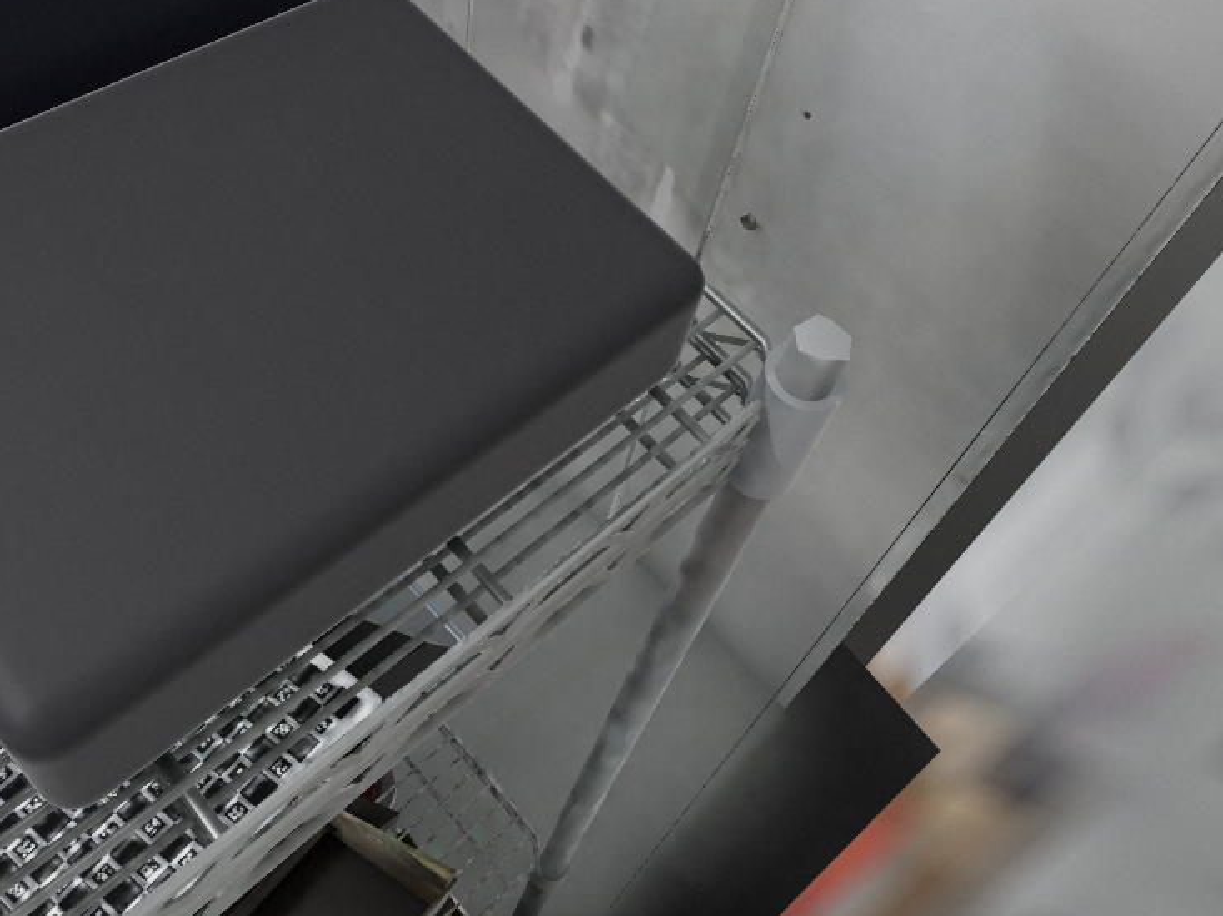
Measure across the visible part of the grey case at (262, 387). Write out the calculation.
True span ~ 20.1 cm
Opposite edges: (53, 108), (402, 574)
Span in the image = sqrt((402 - 53)**2 + (574 - 108)**2) = 582 px
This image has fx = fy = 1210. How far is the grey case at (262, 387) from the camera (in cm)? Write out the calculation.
Depth = focal length * true span / span in the image = 1210 * 20.1 / 582 = 41.8 cm
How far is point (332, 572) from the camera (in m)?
0.360
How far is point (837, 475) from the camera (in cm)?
159.2
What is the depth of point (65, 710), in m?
0.308
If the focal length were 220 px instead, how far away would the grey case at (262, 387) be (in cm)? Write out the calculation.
Depth = focal length * true span / span in the image = 220 * 20.1 / 582 = 7.6 cm
